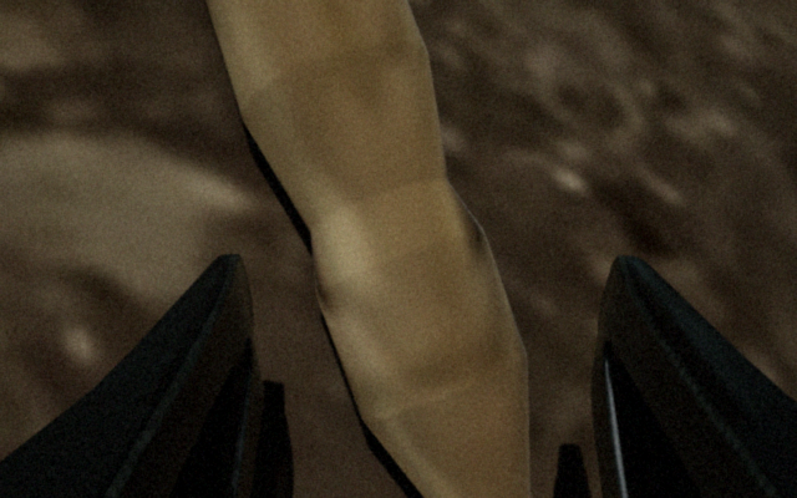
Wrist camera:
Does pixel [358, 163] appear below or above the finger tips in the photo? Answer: Pixel [358, 163] appears above the finger tips in the photo.
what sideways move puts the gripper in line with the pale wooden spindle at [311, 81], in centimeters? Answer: I need to move sideways to line up with the pale wooden spindle at [311, 81], and the move is 1.8 centimeters to the left.
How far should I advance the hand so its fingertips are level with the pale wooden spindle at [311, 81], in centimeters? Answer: The pale wooden spindle at [311, 81] lies ahead of the gripper tips, along the gripper axis, by 3.6 centimeters.
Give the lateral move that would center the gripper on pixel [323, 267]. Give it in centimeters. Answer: I need to move sideways to line up with pixel [323, 267], and the move is 1.7 centimeters to the left.
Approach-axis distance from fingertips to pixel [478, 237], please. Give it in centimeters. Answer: Projected onto the approach axis, the distance from the fingertips to pixel [478, 237] comes to 2.2 centimeters.
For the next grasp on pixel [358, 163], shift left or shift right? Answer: Pixel [358, 163] is positioned to the gripper's left.
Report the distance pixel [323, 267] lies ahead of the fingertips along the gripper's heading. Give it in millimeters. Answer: For the fingertips to be even with pixel [323, 267], the arm must advance 18 millimeters.
